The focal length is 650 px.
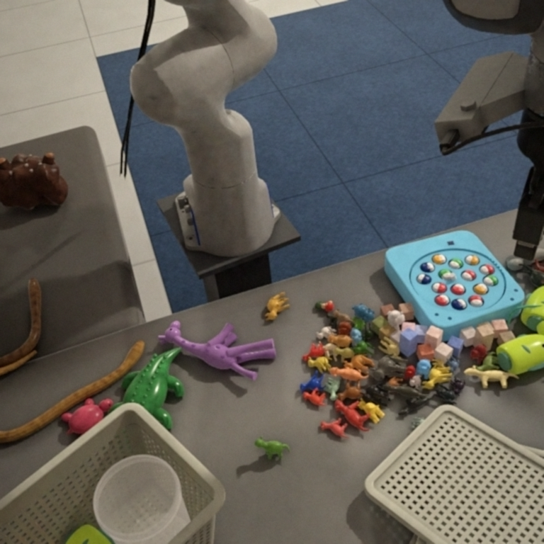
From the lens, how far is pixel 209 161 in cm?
101.9

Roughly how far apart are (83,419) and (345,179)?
1.267 metres

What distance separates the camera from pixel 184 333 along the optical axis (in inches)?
40.56

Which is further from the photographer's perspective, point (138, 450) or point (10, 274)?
point (10, 274)

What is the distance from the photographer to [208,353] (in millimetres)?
962

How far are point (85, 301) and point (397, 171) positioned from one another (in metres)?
1.174

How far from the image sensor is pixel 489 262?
3.416 ft

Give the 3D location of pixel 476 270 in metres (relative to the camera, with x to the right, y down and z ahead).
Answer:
(0.326, -0.003, 1.032)

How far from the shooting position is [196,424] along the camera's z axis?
0.911 meters

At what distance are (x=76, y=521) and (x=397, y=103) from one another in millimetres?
1837

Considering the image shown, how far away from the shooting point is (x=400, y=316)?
96.0 centimetres

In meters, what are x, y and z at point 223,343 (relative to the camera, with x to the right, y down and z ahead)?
(-0.074, 0.110, 0.992)

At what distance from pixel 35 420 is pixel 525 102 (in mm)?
751

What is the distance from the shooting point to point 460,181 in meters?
1.916

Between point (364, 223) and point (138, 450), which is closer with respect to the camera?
point (138, 450)

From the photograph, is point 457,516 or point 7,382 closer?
point 457,516

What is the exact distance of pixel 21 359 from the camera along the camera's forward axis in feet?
3.303

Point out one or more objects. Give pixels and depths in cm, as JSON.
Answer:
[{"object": "blue fishing game", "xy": [439, 316], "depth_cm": 96.7}, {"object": "basket lid", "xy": [475, 428], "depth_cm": 84.8}, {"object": "small toy animal", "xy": [493, 375], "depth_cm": 90.9}]
